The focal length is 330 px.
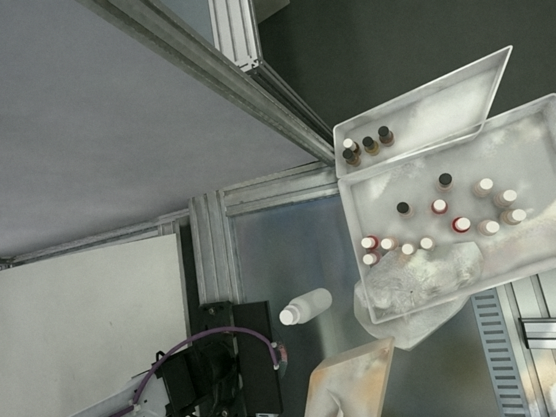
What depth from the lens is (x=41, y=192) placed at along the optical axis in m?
0.502

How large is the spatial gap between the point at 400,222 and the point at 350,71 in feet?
3.996

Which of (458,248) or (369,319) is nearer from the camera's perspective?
(458,248)

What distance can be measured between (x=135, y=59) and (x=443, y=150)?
415 mm

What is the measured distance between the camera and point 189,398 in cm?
48.7

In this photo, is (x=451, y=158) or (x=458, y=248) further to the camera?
(x=451, y=158)

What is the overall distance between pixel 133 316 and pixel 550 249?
73.6 centimetres

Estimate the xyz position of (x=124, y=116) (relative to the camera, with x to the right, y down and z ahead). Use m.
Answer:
(-0.148, -0.089, 0.320)

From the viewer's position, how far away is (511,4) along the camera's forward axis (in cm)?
126.3

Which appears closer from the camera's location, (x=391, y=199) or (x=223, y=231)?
(x=391, y=199)

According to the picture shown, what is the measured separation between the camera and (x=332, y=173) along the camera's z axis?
1.799 feet

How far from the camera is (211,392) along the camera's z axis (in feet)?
1.694

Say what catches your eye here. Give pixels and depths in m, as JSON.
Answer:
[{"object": "spray bottle", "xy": [309, 302], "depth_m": 0.443}, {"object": "crumpled white wrapping", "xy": [404, 269], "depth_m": 0.453}, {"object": "nail polish", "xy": [372, 150], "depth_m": 0.493}]

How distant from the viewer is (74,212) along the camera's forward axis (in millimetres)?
648

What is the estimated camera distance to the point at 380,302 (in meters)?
0.459

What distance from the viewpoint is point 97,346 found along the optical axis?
0.751m

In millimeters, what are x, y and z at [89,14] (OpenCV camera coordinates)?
(-112, -115, 197)

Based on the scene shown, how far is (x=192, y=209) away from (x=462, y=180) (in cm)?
47.9
